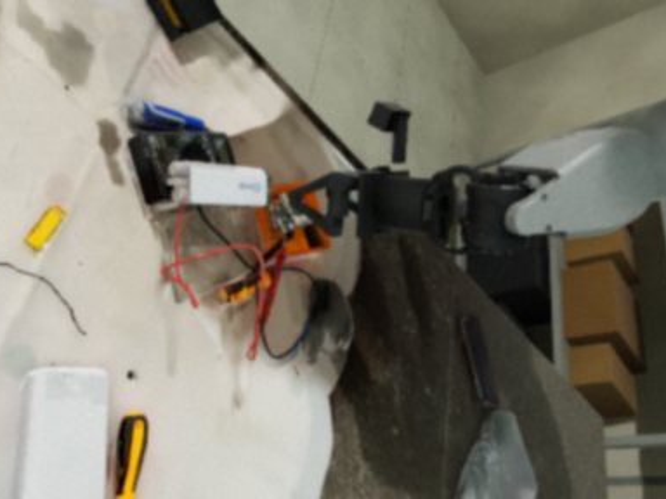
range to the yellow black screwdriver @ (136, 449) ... 50.9 centimeters.
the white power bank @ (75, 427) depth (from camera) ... 47.8 centimeters.
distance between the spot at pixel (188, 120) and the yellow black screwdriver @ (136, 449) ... 32.3 centimeters.
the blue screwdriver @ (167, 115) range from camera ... 62.3 centimeters.
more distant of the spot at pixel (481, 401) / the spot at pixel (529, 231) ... The spot at pixel (481, 401).
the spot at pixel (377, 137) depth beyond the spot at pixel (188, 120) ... 195.8 centimeters.
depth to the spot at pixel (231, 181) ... 63.2 centimeters.
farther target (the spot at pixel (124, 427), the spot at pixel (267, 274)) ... The spot at pixel (267, 274).
